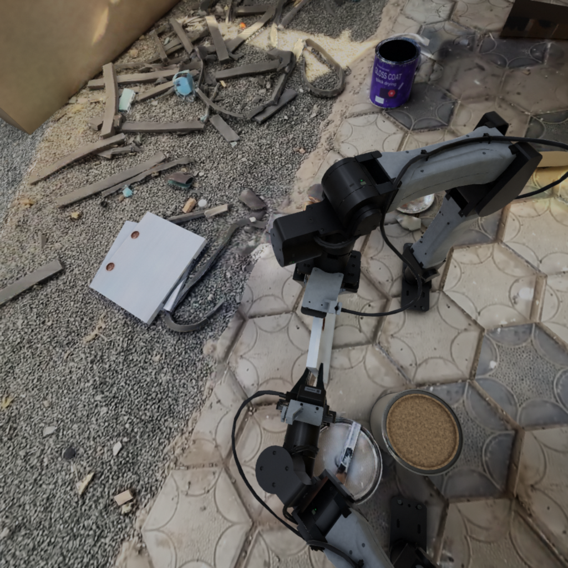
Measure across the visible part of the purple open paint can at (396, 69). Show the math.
Actual size ≈ 14.5 cm
Edges: (373, 61), (414, 76)
Apparent size = √((414 - 373)² + (76 - 61)²) = 44 px
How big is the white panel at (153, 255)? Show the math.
Actual size ≈ 30.2 cm
Edges: (119, 305), (175, 224)
Apparent size = √((175 - 119)² + (305 - 224)²) = 98 px
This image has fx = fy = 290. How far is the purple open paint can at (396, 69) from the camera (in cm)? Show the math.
Depth = focal length × actual size / apparent size = 290 × 14.5 / 44 = 95.6 cm
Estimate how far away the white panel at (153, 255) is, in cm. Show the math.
Depth = focal length × actual size / apparent size = 290 × 30.2 / 98 = 89.4 cm
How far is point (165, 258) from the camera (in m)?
0.91
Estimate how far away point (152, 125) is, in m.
1.18
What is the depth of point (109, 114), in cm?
121.7
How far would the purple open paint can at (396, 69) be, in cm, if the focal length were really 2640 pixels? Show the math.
Depth = focal length × actual size / apparent size = 2640 × 14.5 / 44 = 870.0 cm
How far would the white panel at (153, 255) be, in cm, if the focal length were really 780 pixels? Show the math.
Depth = focal length × actual size / apparent size = 780 × 30.2 / 98 = 240.4 cm
